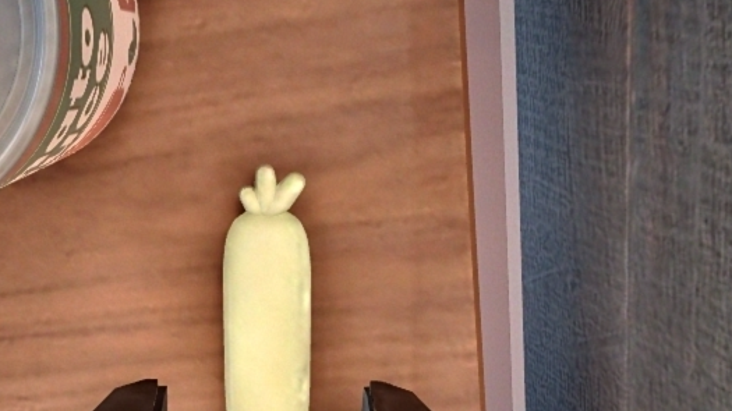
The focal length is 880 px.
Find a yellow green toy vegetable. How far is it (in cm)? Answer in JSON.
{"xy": [268, 386], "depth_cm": 21.9}
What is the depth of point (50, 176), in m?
0.220
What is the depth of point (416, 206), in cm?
22.1
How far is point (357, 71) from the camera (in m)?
0.212
